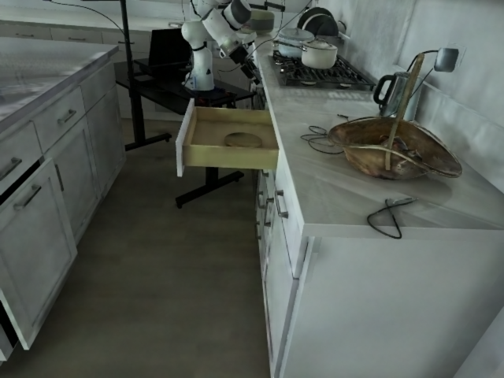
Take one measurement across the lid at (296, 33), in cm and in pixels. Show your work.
Actual size ≈ 23.5 cm
Edges: (278, 32), (314, 35)
Apparent size = √((314 - 278)² + (35 - 32)²) = 36 px
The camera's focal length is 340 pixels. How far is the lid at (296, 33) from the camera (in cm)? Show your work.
Distance from the camera = focal length × actual size / apparent size = 340 × 23.5 / 36 = 221.9 cm
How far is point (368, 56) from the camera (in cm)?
204.7
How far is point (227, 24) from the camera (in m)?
1.427
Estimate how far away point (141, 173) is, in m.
2.753
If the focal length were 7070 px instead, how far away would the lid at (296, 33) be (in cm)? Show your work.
Distance from the camera = focal length × actual size / apparent size = 7070 × 23.5 / 36 = 4615.1 cm
